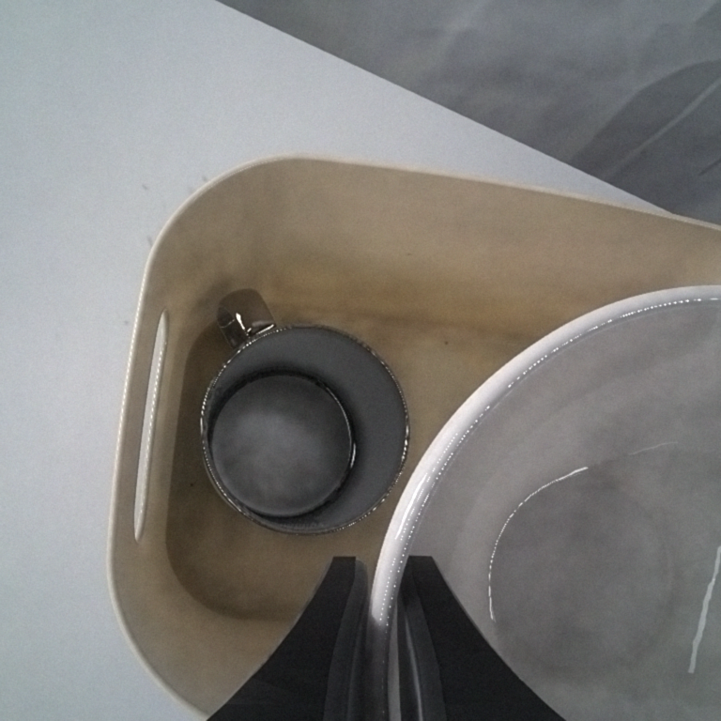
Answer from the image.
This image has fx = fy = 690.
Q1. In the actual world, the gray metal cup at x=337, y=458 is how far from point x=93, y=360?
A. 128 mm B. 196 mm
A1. A. 128 mm

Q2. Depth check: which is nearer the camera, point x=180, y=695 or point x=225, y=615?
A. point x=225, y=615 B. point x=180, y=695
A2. B. point x=180, y=695

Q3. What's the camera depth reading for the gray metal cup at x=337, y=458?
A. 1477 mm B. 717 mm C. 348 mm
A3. C. 348 mm

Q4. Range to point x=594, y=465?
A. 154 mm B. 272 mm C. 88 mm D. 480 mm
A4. A. 154 mm

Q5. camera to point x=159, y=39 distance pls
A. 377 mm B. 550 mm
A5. A. 377 mm

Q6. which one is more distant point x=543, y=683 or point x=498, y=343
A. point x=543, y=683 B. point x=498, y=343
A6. B. point x=498, y=343

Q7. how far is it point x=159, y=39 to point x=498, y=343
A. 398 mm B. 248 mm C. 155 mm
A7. B. 248 mm

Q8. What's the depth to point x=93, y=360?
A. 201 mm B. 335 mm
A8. B. 335 mm

